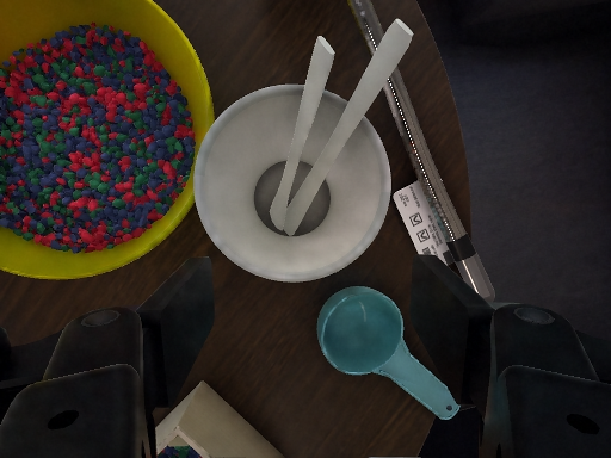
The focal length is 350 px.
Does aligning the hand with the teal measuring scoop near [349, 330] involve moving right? yes
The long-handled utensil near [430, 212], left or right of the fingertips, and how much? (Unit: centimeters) 9.2 cm to the right
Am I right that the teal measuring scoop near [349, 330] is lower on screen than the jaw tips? yes
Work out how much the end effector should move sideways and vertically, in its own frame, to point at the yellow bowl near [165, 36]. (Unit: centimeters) 8.5 cm to the left, 10.4 cm up
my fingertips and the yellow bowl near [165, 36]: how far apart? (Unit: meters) 0.185 m
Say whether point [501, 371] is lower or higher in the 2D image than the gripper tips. lower
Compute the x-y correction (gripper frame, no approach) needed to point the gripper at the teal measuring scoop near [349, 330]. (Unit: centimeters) 3.1 cm to the right, 9.7 cm down
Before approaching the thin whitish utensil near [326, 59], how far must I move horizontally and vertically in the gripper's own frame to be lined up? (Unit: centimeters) 0.6 cm to the right, 7.2 cm up
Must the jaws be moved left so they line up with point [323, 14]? no
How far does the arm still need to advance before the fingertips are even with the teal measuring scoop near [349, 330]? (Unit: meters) 0.142 m
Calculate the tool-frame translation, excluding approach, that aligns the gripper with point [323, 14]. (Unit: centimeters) 1.2 cm to the right, 13.7 cm up
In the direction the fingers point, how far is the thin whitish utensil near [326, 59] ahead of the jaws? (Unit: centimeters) 3.7 cm
